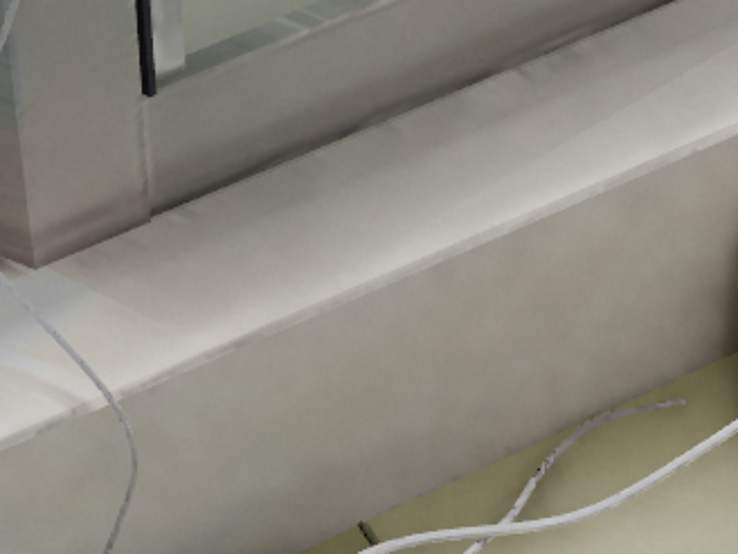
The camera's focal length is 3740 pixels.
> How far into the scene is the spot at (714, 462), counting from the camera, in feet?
4.9
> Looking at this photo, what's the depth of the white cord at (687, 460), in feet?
4.7
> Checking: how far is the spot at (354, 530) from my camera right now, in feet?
4.9
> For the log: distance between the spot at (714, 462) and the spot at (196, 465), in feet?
0.7
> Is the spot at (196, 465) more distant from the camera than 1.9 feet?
Yep.
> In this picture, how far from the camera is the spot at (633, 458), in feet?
4.9
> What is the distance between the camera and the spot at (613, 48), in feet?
4.8
